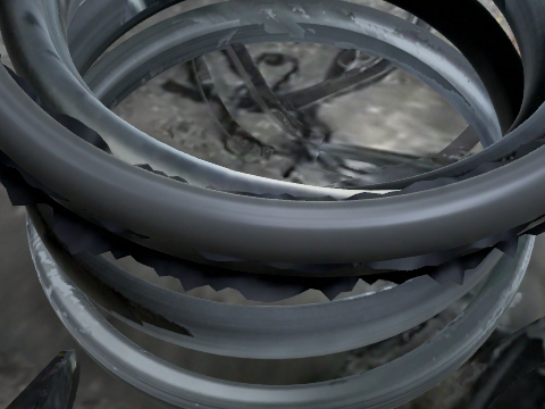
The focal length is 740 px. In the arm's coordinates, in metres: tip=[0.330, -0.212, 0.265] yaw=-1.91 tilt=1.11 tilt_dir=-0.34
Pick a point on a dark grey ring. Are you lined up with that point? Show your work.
Dark grey ring: at (451, 220)
Where the gripper would land if lowered straight down: below the picture
Gap right in the picture ≈ 0.032 m
Gap up in the picture ≈ 0.032 m
Picture right, in the arm's axes = (cos(yaw), sin(yaw)) = (cos(-1.91), sin(-1.91)) = (-0.333, -0.943)
Picture up, in the arm's axes = (-sin(yaw), cos(yaw)) = (0.943, -0.333)
Move = gap right × picture right + gap up × picture up = 0.032 × (-0.333, -0.943) + 0.032 × (0.943, -0.333) = (0.020, -0.041) m
New position = tip + move = (0.330, -0.212) + (0.020, -0.041) = (0.350, -0.253) m
Length of the move = √(0.020² + (-0.041)²) = 0.046 m
Lined up (within 0.02 m)? 0.046 ≥ 0.02, so no
